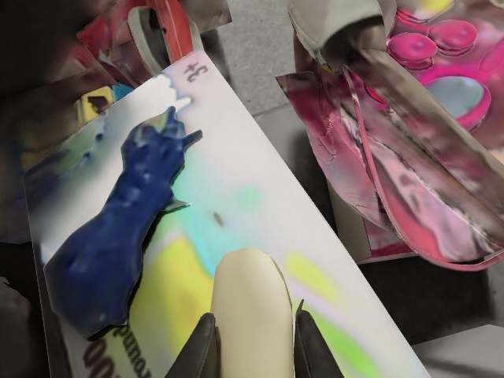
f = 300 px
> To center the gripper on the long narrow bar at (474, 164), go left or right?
right
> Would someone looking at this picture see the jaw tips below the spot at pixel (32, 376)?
No.
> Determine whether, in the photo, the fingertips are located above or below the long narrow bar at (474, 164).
Below.
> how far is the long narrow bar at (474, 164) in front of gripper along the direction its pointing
Approximately 97 millimeters.
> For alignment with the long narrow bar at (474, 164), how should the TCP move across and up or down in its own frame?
Right 121 millimeters and up 14 millimeters.
